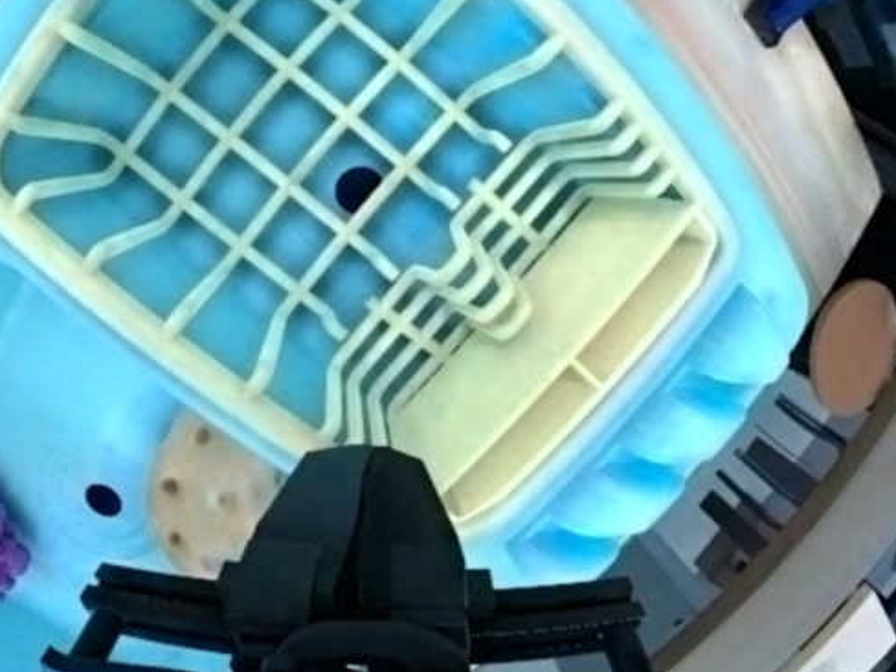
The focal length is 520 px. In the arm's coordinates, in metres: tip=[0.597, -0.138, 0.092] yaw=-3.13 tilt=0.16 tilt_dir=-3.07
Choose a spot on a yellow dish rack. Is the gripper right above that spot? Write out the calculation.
Yellow dish rack: pixel (649, 278)
Spot straight below the gripper: (353, 373)
Gap right in the picture ≈ 0.085 m
Gap up in the picture ≈ 0.043 m
Picture right, in the arm's axes = (cos(yaw), sin(yaw)) = (cos(-3.13), sin(-3.13)) = (-1.000, -0.012)
Picture up, in the arm's axes = (-sin(yaw), cos(yaw)) = (0.012, -1.000)
Move = gap right * picture right + gap up * picture up = 0.085 * (-1.000, -0.012) + 0.043 * (0.012, -1.000) = (-0.084, -0.044) m
Target = tip + move = (0.597, -0.138) + (-0.084, -0.044) = (0.513, -0.182) m
Length of the move = sqrt((-0.084)^2 + (-0.044)^2) = 0.095 m
Lined up (within 0.02 m)? 0.095 >= 0.02, so no
